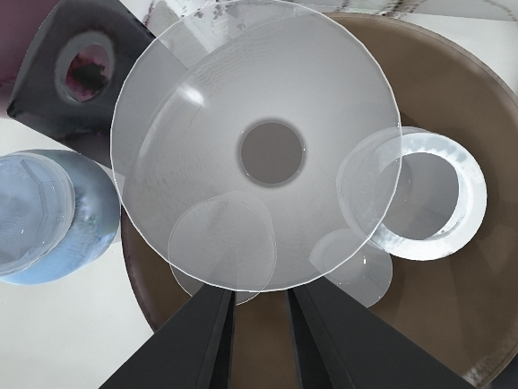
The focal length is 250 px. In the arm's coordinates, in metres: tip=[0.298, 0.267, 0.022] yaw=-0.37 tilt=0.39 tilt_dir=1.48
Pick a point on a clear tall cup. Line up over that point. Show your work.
Clear tall cup: pixel (283, 157)
Spot straight below the gripper: (267, 216)
Error right in the image ≈ 0.013 m
Error up in the image ≈ 0.042 m
Image right, in the arm's axes = (cos(yaw), sin(yaw)) = (cos(-0.37), sin(-0.37)) = (0.932, -0.362)
Image up, in the arm's axes = (-sin(yaw), cos(yaw)) = (0.362, 0.932)
Move = error right × image right + error up × image up = 0.013 × (0.932, -0.362) + 0.042 × (0.362, 0.932) = (0.027, 0.034) m
New position = tip + move = (0.298, 0.267) + (0.027, 0.034) = (0.325, 0.301) m
Distance to move = √(0.027² + 0.034²) = 0.043 m
Lined up before moving (within 0.02 m)? 0.043 ≥ 0.02, so no
